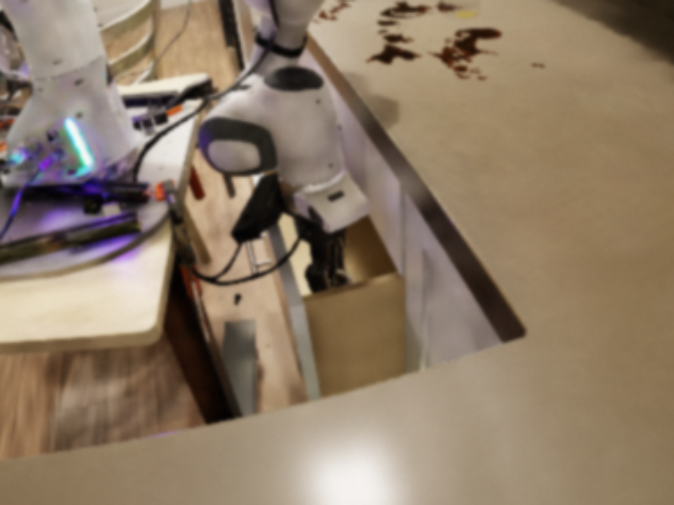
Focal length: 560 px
<question>The spot at pixel x=68, y=41 to the spot at pixel x=141, y=313, how far? Use mm. Reply in plain English.</question>
<answer>Just about 357 millimeters.</answer>
<question>How much further away from here is the seat at x=129, y=61 than the spot at pixel x=480, y=484? Use mm. Reply in plain English.</question>
<answer>Looks like 917 millimeters.</answer>
<question>What is the Euclidean distance between the spot at pixel x=480, y=484 and the seat at x=129, y=61? Use mm. Reply in plain English.</question>
<answer>1218 millimeters or so.</answer>
<question>Is the spot at pixel x=238, y=327 at a shallower depth than the spot at pixel x=50, y=241?</question>
<answer>No.</answer>
<question>Checking: how far is the spot at pixel x=68, y=41 from my camera right now? Use mm. Reply in plain English.</question>
<answer>611 millimeters or so.</answer>
<question>the depth at the spot at pixel x=141, y=313? Use mm. Reply in plain English.</question>
<answer>The depth is 554 millimeters.</answer>
<question>From where the camera is, is the spot at pixel x=136, y=343 the more distant one compared to the spot at pixel x=591, y=57?</question>
<answer>No.</answer>
